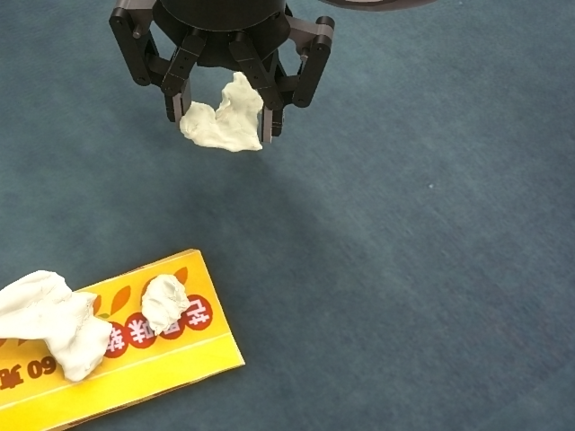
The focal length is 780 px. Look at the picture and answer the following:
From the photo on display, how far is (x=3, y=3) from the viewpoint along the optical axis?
0.677 metres

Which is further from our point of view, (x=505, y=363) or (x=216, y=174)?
(x=216, y=174)

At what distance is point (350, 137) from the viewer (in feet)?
1.991

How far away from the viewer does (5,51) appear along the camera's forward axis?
644mm

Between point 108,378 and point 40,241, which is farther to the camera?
point 40,241

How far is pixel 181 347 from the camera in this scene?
47.6 centimetres

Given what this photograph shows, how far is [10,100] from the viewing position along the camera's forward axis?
614 mm

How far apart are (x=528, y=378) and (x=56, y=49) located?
1.477 feet

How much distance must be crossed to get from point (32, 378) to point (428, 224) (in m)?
0.288

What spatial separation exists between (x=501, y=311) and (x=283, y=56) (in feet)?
0.920

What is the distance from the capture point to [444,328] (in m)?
0.517

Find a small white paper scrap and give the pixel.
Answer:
[155, 303]

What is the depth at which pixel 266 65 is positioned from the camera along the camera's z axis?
494mm

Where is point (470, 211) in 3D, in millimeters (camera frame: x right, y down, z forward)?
(135, -3, 572)

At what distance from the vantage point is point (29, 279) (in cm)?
45.2

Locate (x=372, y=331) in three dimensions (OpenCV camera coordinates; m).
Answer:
(0.056, 0.077, 0.513)

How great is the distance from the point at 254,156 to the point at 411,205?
0.406 feet

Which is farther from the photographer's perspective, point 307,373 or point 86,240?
point 86,240
